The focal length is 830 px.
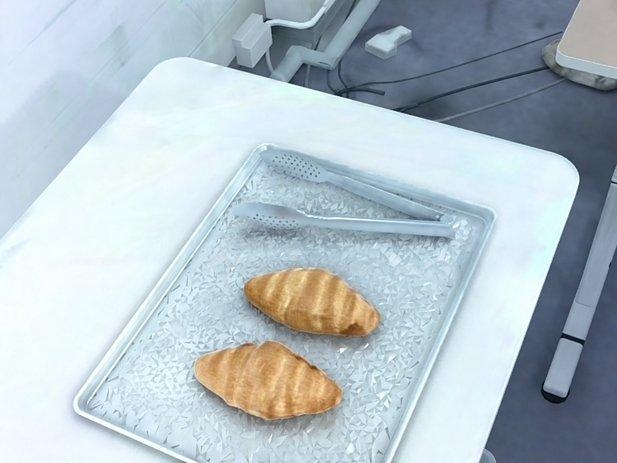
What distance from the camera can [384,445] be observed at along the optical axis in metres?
0.774

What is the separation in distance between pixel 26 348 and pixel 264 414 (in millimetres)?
277

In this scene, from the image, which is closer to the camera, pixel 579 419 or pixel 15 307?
pixel 15 307

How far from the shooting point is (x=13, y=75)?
1663 millimetres

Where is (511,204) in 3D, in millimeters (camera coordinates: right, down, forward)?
(235, -31, 963)

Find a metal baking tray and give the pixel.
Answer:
[479,214]

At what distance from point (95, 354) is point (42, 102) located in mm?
1049

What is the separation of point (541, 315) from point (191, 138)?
1.141 m

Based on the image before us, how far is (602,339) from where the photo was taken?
6.139 ft

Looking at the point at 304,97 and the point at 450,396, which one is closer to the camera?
the point at 450,396

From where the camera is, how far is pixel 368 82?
250.1 cm

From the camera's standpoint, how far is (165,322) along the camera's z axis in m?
0.884

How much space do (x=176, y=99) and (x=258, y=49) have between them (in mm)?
1479

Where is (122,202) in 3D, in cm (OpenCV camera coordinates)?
(-22.5, -3.5, 100.4)

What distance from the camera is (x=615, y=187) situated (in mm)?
1600

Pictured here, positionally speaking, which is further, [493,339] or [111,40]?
[111,40]

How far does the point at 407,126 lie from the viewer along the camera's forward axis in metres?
1.060

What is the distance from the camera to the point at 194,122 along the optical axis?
109.1 centimetres
